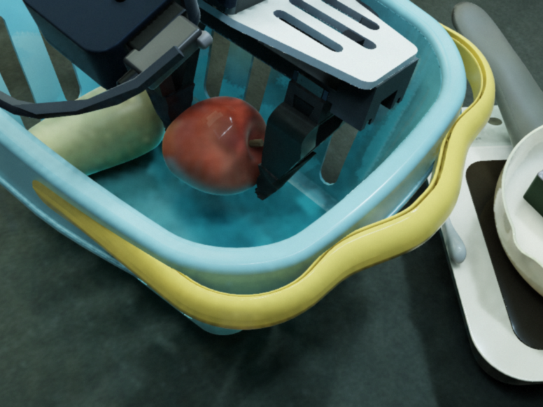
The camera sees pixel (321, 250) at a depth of 11 inches.
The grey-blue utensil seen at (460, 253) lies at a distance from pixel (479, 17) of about 6 inches.
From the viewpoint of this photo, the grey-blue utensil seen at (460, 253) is 15 inches away.
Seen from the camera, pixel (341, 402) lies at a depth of 15 inches.
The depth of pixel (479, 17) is 17 inches.
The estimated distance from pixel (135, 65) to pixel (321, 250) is 4 inches.
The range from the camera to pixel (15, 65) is 20 inches.
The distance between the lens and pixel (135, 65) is 10 inches.
